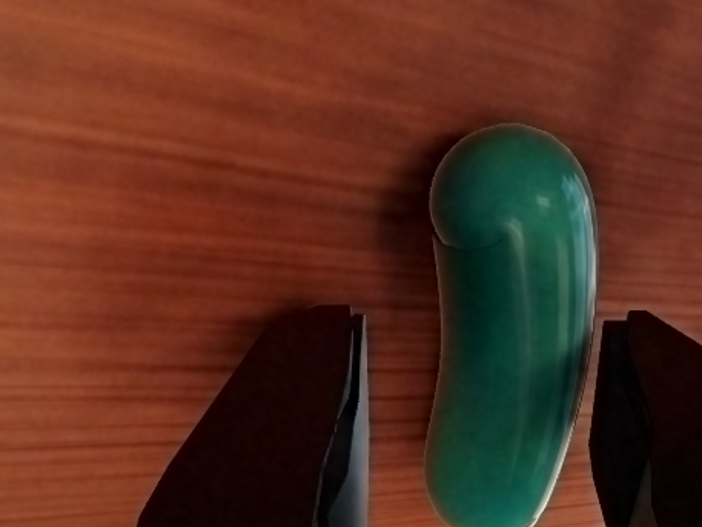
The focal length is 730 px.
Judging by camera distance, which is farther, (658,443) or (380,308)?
(380,308)

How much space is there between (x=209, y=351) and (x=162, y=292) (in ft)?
0.037

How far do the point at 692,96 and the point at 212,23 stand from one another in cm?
7.0

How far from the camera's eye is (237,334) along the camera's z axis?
0.100 meters

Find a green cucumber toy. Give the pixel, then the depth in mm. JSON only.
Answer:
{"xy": [539, 261], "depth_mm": 84}

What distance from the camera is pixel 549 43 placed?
93 mm

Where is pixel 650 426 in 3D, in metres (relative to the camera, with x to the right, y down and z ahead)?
(0.031, 0.017, 0.073)

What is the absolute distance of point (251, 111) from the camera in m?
0.085

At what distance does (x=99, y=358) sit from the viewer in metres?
0.095

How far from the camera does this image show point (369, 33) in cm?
8.5

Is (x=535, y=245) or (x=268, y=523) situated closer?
(x=268, y=523)

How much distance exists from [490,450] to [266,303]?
37 millimetres

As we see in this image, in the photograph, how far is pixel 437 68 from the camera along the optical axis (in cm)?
9.0

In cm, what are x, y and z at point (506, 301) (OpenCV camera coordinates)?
(1.9, 0.5, 8.7)

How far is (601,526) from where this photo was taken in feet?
0.522

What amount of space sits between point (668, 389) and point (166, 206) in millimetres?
61

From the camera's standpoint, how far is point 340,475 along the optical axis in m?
0.067

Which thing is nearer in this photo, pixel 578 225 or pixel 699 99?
pixel 578 225
